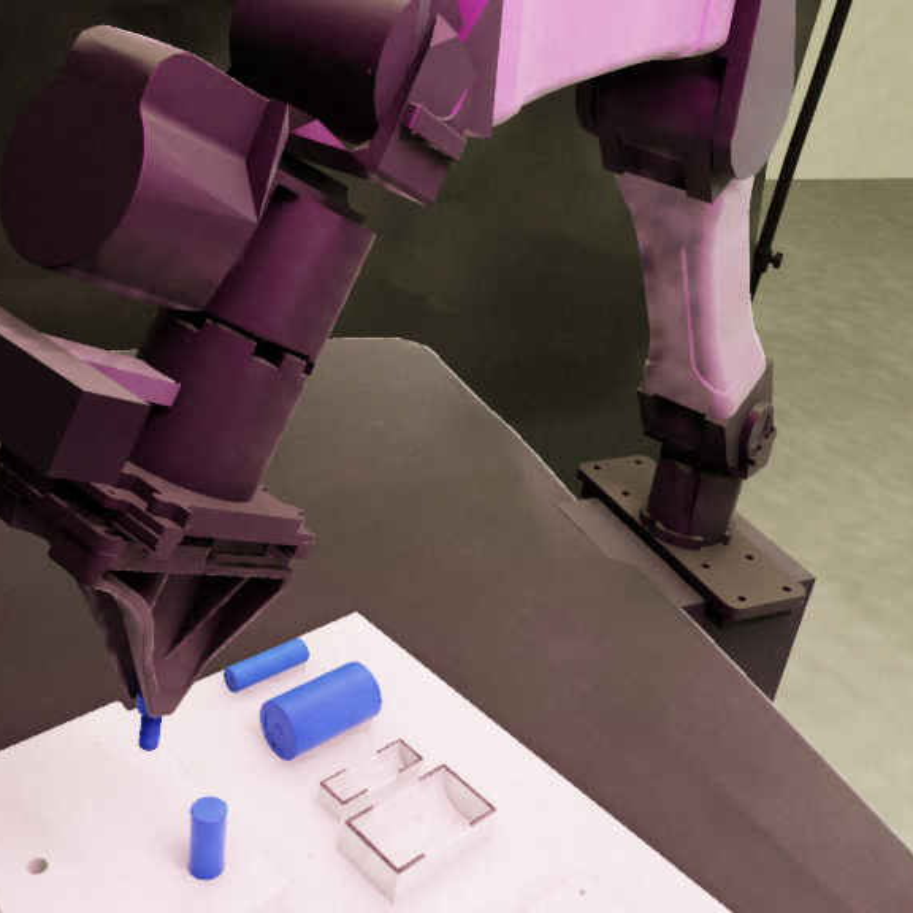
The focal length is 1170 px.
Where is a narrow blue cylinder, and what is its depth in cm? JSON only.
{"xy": [249, 669], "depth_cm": 65.1}
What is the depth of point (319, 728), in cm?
60.5
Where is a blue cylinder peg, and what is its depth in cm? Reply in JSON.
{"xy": [200, 853], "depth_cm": 51.6}
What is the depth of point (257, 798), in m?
0.588
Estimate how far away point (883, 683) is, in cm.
199.1
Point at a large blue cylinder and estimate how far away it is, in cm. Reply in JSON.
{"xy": [346, 687], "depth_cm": 62.2}
